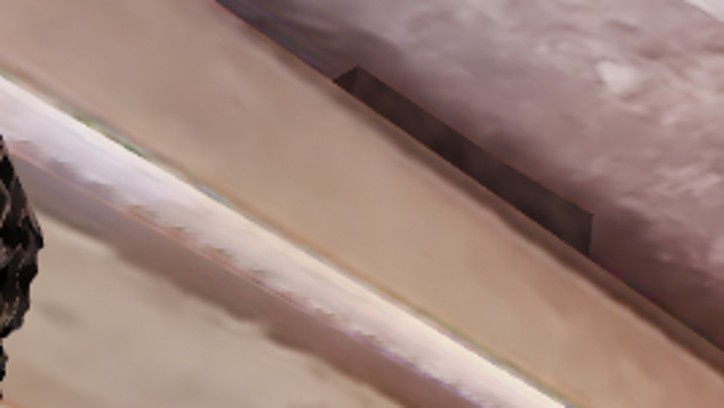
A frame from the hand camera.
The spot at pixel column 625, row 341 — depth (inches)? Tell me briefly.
In camera coordinates, the spot at pixel column 625, row 341 has a depth of 18.5 in.
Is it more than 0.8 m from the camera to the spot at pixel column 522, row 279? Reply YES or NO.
NO
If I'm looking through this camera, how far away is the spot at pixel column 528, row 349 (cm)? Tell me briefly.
Measured from the camera, the spot at pixel column 528, row 349 is 43.9 cm away.
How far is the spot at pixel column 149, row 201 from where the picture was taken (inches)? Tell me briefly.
The spot at pixel column 149, row 201 lies at roughly 14.9 in from the camera.
